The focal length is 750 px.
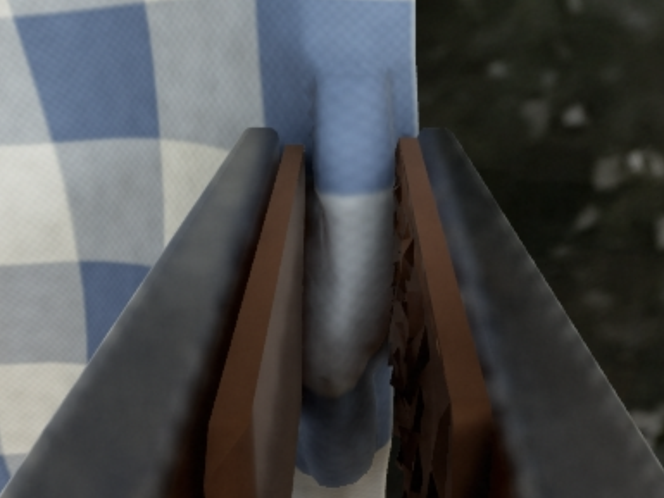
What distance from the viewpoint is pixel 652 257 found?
0.146m

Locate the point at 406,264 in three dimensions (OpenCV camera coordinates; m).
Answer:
(0.006, 0.001, 0.059)

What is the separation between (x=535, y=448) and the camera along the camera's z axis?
0.034m

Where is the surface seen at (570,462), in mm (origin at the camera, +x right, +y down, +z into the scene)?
(10, 9, 33)

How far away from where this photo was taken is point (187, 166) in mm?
102

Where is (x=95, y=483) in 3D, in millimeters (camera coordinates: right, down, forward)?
(-10, 10, 33)

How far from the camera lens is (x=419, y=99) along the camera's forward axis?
0.142m

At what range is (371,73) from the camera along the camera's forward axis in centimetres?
7.7

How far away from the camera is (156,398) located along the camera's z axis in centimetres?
3.8

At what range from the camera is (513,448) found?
1.37 inches

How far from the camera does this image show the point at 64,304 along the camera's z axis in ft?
0.407

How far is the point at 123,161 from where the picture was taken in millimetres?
111
